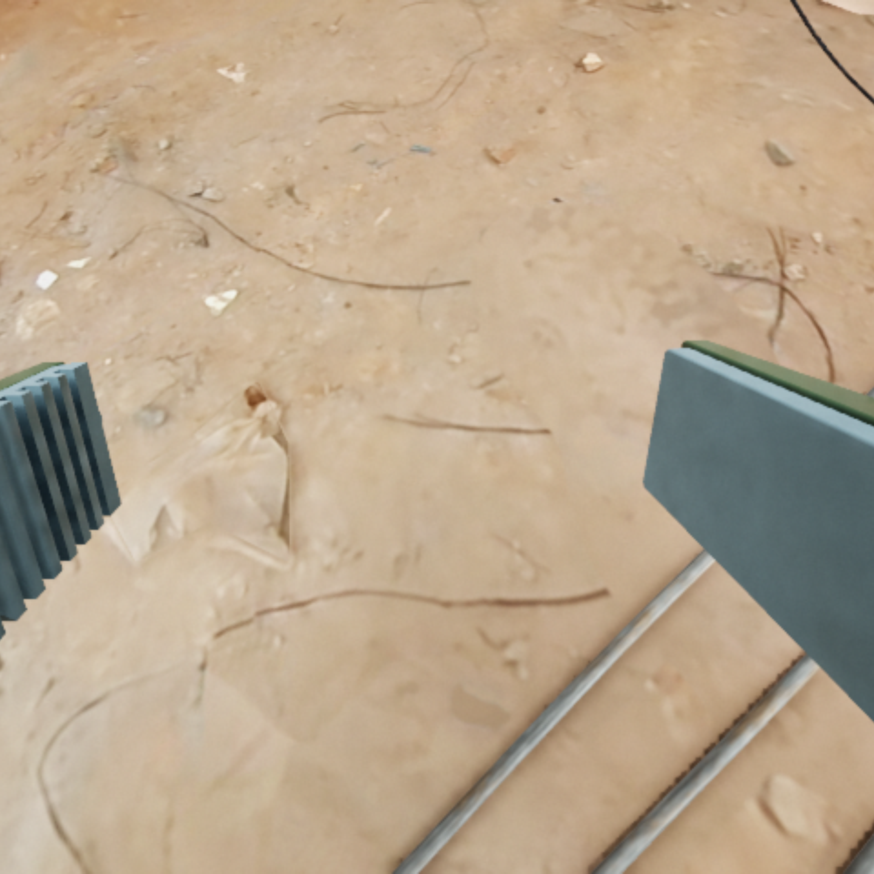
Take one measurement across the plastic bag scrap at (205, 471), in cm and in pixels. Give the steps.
Real size ≈ 9.6 cm
Edges: (137, 471), (289, 471)
Size in the image = 289 - 137 = 152 px
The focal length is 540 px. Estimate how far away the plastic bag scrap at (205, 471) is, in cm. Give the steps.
Distance from the camera = focal length * real size / size in the image = 540 * 9.6 / 152 = 34.1 cm
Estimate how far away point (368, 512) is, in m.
0.317
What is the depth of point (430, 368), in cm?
35.5
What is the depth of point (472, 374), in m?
0.351
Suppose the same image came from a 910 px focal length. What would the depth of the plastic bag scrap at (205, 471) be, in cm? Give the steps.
Distance from the camera = focal length * real size / size in the image = 910 * 9.6 / 152 = 57.5 cm
